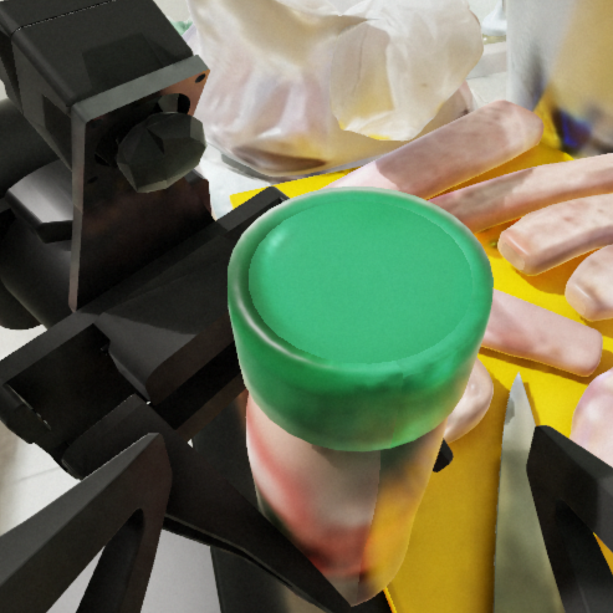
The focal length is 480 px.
sideways and vertical correction to aim the gripper at the spot at pixel [367, 121]? In millimetres, please. Leave out the unit. Count right and up as positive. -> 16, 30
Robot, how far are your fingertips from the spot at pixel [157, 387]? In millimetres, please. Leave out the unit. -> 56
How far should I advance the hand so its fingertips are level with the spot at pixel [367, 121]? In millimetres, please. Leave out the unit. -> 275
